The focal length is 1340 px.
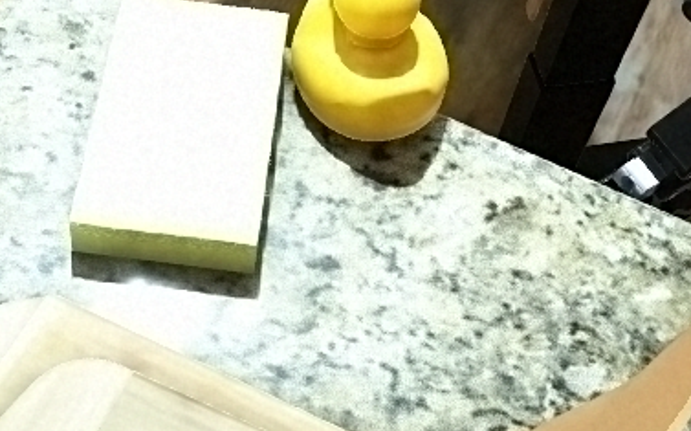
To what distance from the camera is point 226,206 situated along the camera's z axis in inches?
19.79

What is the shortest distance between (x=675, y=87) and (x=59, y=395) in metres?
1.38

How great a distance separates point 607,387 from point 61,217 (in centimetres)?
21.8

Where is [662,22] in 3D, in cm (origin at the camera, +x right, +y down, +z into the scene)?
(42.3, -25.6, 175.8)

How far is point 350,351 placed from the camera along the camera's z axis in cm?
50.1

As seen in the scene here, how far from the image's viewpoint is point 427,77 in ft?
1.75

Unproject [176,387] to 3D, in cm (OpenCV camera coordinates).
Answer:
(-5.8, 6.0, 46.9)

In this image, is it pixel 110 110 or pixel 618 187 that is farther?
pixel 618 187

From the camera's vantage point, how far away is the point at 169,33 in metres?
0.54

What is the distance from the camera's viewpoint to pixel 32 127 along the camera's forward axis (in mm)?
538

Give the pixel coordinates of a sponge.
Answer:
(219,103)

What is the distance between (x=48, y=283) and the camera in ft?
1.65

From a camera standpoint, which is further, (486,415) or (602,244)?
(602,244)

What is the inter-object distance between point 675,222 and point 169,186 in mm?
208

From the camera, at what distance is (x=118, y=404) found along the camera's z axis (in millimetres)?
446

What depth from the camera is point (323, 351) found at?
50.0 centimetres

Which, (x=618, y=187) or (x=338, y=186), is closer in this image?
(x=338, y=186)

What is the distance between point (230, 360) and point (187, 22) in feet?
0.47
